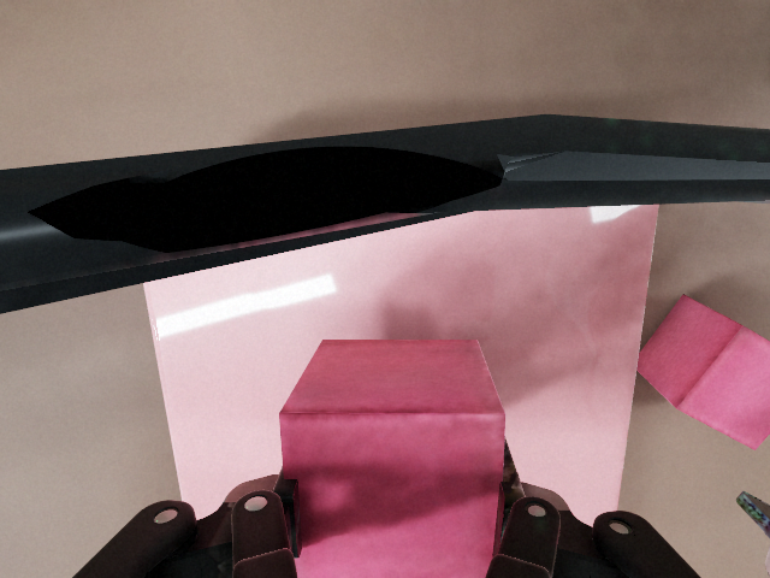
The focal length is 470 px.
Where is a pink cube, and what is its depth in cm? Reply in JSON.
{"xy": [736, 388], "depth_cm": 27.4}
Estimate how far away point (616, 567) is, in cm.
10.7
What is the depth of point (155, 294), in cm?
20.7
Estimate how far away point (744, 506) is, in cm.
23.5
